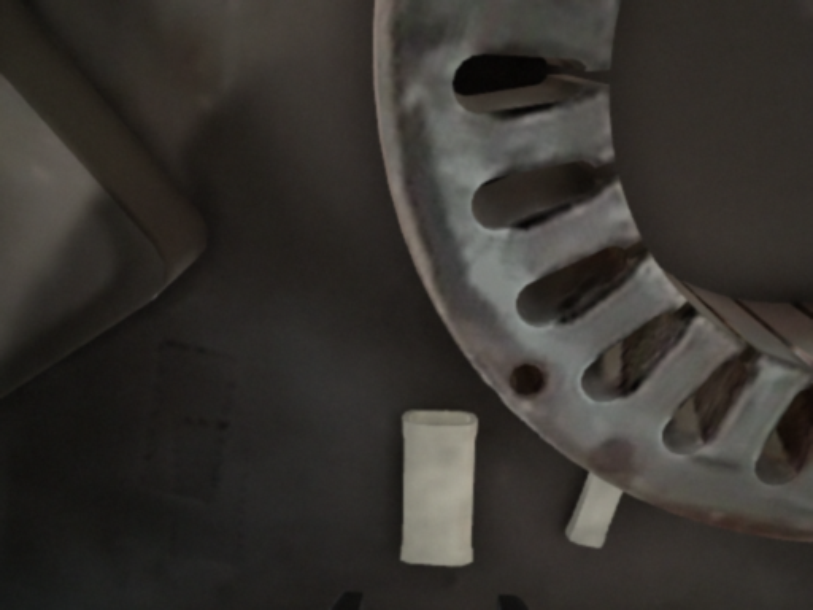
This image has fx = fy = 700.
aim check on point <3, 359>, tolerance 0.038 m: No.
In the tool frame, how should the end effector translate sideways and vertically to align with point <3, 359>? Left by 0.062 m / up by 0.039 m.
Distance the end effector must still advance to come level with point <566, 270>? 0.014 m.
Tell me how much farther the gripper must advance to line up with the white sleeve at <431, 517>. 0.025 m.
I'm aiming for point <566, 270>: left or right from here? Right.
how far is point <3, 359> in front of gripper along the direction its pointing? 0.009 m.
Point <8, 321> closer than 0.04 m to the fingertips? No.
